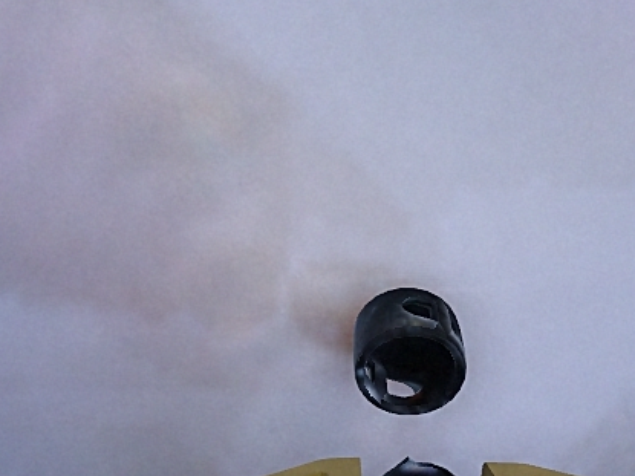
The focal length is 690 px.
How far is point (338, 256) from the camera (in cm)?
10.4
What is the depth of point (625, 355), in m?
0.112
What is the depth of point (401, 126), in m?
0.095
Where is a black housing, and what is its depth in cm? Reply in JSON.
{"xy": [435, 355], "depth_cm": 11.0}
